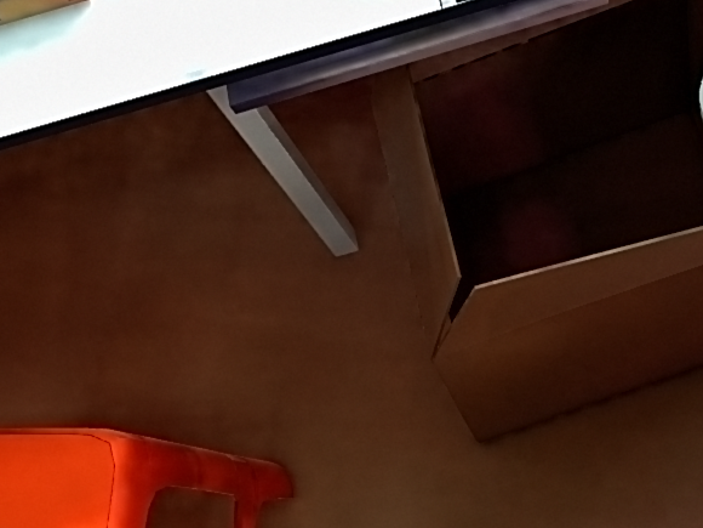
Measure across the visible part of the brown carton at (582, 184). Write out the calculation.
Actual size ≈ 52.8 cm
Edges: (529, 38), (655, 381)
Size in pixels = sqrt((655 - 529)^2 + (381 - 38)^2) = 365 px
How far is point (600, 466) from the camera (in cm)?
195.7
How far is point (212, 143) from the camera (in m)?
2.33
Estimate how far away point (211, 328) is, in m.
2.17
